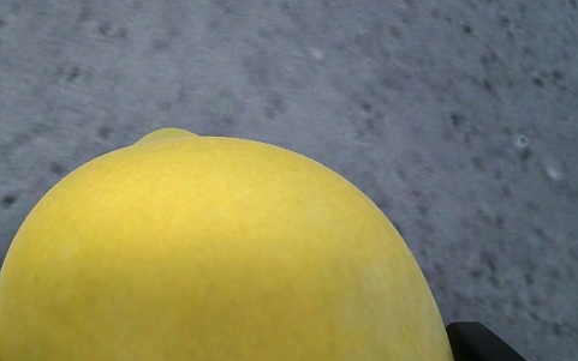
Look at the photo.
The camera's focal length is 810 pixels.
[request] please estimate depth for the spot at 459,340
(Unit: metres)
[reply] Roughly 0.114 metres from the viewpoint.
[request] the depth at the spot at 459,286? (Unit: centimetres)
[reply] It's 17.6 centimetres away.
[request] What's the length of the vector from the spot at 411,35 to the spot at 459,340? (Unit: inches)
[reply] Just about 4.1 inches.
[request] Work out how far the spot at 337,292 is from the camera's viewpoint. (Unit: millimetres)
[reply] 95 millimetres or so.
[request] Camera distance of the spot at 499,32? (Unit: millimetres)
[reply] Roughly 212 millimetres from the viewpoint.
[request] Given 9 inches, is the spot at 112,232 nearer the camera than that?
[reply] Yes
